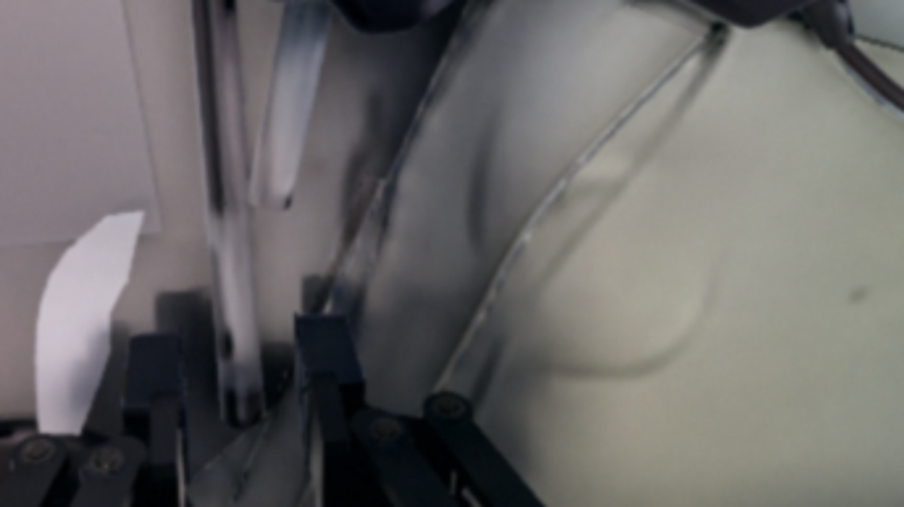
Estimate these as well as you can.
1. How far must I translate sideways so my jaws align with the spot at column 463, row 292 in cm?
Right by 4.2 centimetres.
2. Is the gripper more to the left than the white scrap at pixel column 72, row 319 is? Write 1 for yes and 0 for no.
0
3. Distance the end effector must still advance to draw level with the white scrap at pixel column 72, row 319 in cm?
1.3 centimetres.
